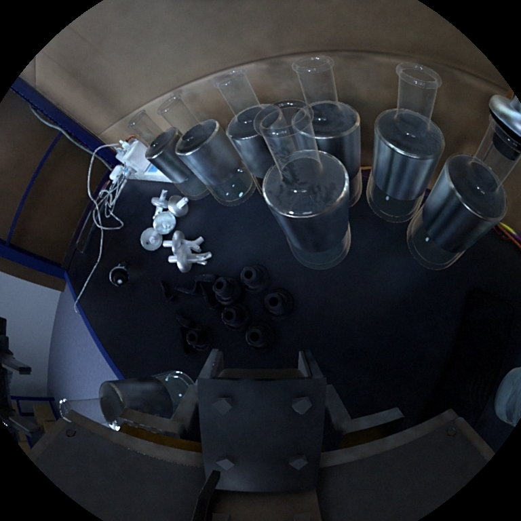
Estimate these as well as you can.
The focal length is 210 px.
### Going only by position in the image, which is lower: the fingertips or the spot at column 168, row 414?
The spot at column 168, row 414 is lower in the image.

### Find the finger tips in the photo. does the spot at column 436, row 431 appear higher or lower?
In the photo, the spot at column 436, row 431 appears lower than the finger tips.

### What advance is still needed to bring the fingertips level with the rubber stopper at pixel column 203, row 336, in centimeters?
Estimated 8.4 cm.

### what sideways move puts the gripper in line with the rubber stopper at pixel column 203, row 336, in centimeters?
6.3 cm left, approximately.

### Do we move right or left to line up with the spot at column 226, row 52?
I'm going with left.

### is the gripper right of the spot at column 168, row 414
Yep

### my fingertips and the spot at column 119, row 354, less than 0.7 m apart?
Yep

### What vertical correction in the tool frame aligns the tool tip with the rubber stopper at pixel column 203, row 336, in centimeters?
You'd move 2.9 cm down.

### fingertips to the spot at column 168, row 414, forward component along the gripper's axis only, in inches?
The spot at column 168, row 414: 0.6 in.

